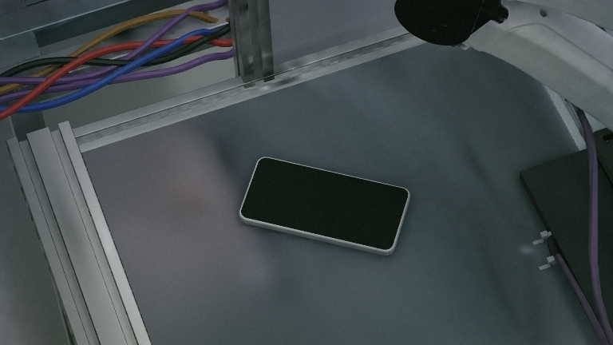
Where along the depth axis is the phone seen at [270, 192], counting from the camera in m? About 1.81 m
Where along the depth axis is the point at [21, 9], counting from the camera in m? About 1.94 m
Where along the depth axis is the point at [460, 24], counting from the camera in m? About 1.59 m
